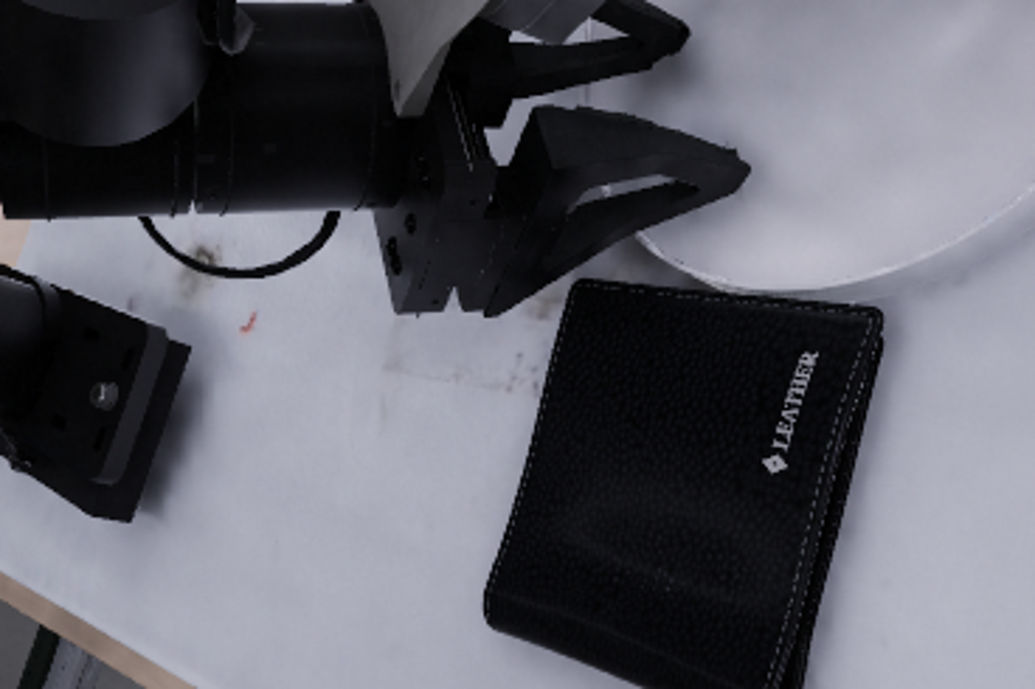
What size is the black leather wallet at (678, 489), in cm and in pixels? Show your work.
Actual size ≈ 11.2 cm
Edge pixels: (633, 685), (725, 292)
Size in pixels = √((725 - 633)² + (685 - 292)²) = 404 px
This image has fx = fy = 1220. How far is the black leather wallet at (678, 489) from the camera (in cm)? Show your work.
Depth = focal length · actual size / size in pixels = 1220 · 11.2 / 404 = 33.8 cm
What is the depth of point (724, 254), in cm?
35.3
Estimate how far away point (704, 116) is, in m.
0.371
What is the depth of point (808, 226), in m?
0.336
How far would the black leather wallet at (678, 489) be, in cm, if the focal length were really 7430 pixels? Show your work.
Depth = focal length · actual size / size in pixels = 7430 · 11.2 / 404 = 206.0 cm
